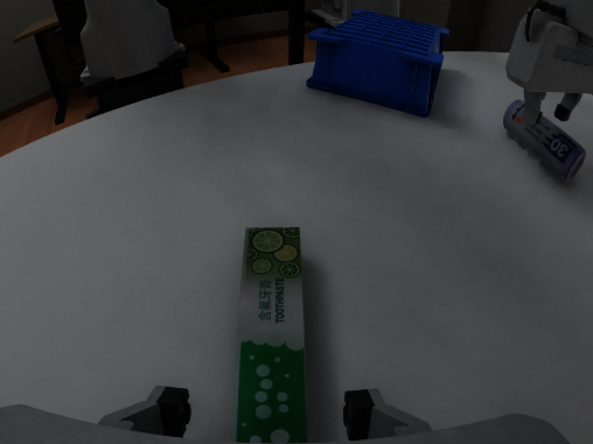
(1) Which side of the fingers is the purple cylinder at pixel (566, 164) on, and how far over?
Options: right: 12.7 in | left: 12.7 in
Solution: right: 12.7 in
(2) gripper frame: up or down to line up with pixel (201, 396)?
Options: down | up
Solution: down
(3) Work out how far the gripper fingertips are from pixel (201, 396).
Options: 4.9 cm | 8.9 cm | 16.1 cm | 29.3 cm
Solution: 4.9 cm
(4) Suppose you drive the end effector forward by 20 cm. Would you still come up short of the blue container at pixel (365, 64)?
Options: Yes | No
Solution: Yes
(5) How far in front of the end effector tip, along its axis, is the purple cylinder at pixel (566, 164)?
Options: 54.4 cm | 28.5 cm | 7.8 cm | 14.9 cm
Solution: 14.9 cm
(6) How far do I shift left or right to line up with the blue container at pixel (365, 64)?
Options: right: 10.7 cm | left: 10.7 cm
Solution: right: 10.7 cm
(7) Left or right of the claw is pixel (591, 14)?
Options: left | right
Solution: right
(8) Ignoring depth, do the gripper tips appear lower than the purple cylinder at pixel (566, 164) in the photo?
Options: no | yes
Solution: yes
